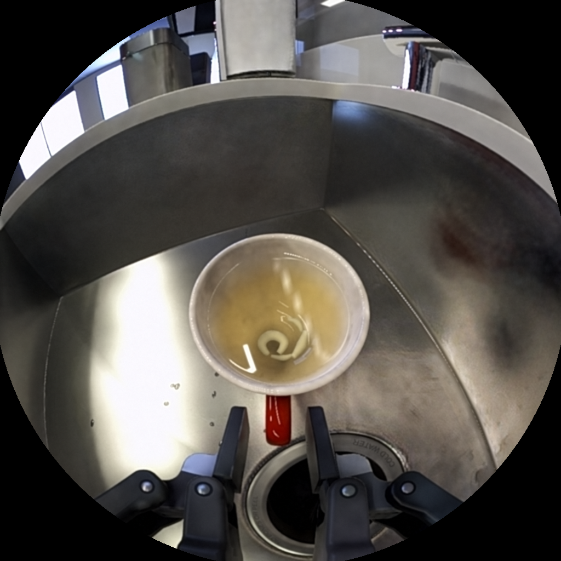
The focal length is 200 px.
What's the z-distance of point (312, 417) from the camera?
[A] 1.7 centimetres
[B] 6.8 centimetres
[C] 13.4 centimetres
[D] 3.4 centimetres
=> [B]
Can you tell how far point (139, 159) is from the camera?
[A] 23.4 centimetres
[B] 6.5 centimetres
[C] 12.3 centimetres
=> [C]
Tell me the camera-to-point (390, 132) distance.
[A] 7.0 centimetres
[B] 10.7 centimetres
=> [B]
